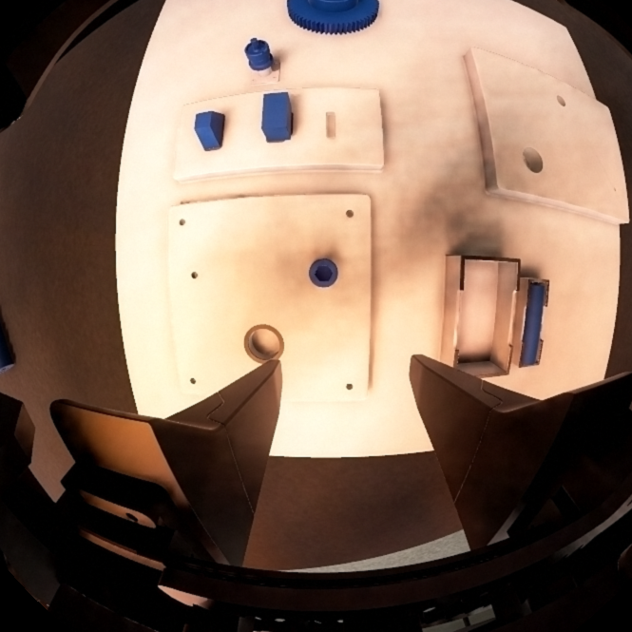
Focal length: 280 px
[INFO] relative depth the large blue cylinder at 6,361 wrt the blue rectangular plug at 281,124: 5.6 centimetres
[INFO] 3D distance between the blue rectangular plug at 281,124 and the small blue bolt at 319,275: 7.4 centimetres
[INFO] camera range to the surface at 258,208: 13.5 centimetres
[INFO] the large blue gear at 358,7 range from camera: 10.3 centimetres
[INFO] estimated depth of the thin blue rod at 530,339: 13.7 centimetres
